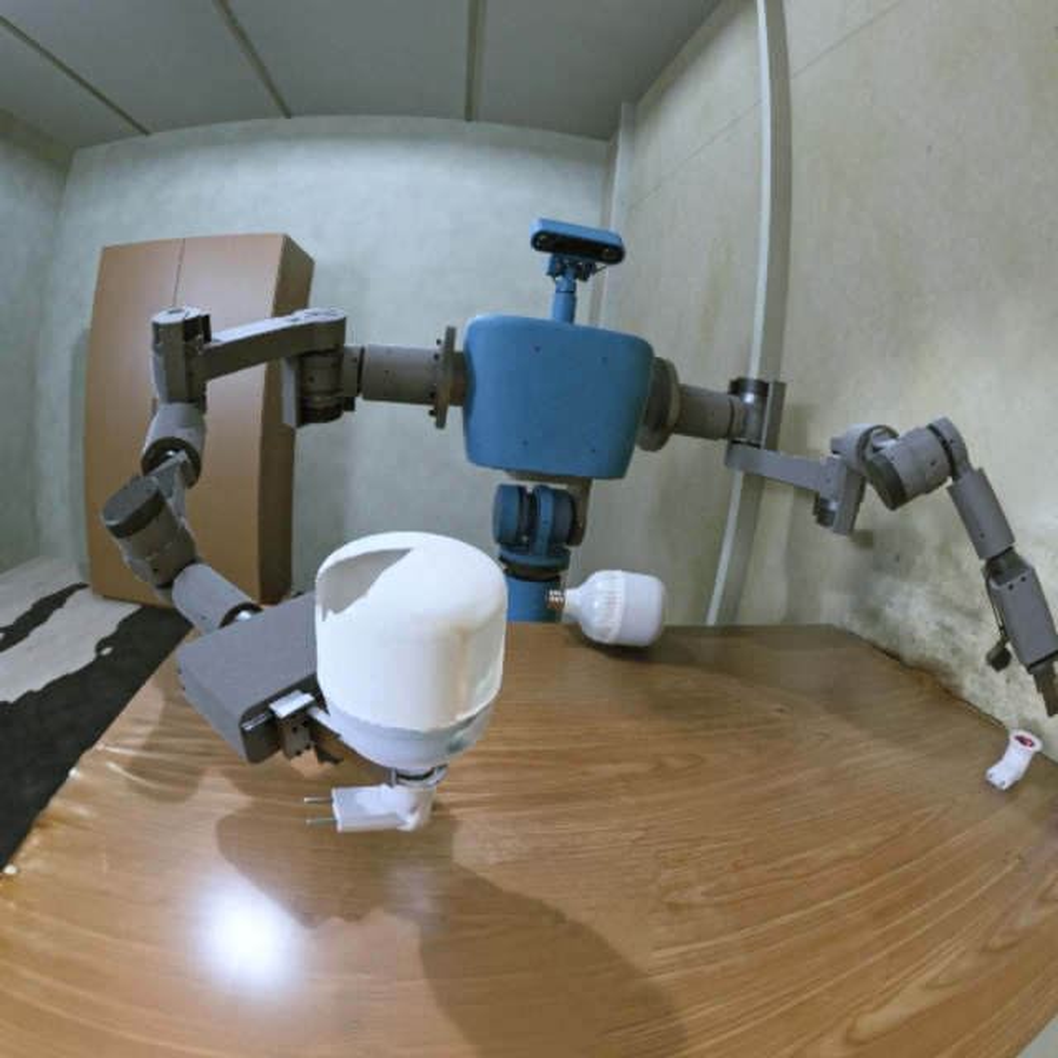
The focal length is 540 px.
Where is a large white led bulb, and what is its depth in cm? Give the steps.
Position in the image: (615, 605)
Edges: (545, 601), (667, 611)
Apparent size = √((667 - 545)² + (611 - 601)²) = 122 px
True size ≈ 15.5 cm
Distance = focal length × true size / apparent size = 540 × 15.5 / 122 = 68.6 cm
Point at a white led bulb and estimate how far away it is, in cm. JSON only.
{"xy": [405, 612], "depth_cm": 21.1}
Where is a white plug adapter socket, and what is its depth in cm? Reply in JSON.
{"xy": [1017, 766], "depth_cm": 36.7}
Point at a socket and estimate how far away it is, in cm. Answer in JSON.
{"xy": [359, 807], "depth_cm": 28.2}
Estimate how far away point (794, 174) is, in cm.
94.8
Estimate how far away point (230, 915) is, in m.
0.220
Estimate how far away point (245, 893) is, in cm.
24.0
